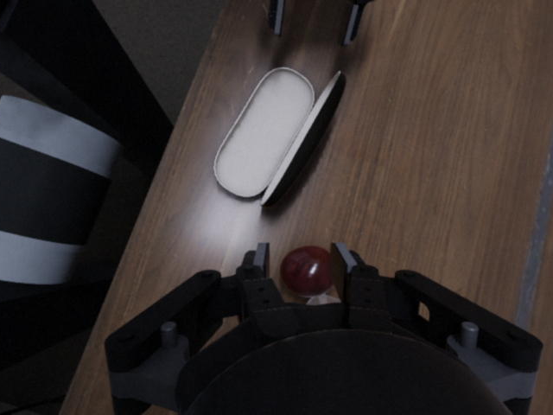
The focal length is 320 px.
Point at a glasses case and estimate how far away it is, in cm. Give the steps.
Location: (254, 156)
Edges: (238, 196), (309, 80)
Size in pixels = sqrt((309 - 238)**2 + (196 - 80)**2) = 136 px
Physical size ~ 16.4 cm
Distance from the camera = focal length * physical size / size in pixels = 320 * 16.4 / 136 = 38.6 cm
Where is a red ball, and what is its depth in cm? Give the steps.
Location: (312, 260)
Edges: (302, 246), (308, 297)
Size in pixels = sqrt((308 - 302)**2 + (297 - 246)**2) = 51 px
Physical size ~ 5.2 cm
Distance from the camera = focal length * physical size / size in pixels = 320 * 5.2 / 51 = 32.6 cm
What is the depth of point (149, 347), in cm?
10.0
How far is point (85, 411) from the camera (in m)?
0.334
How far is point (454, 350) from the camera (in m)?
0.104
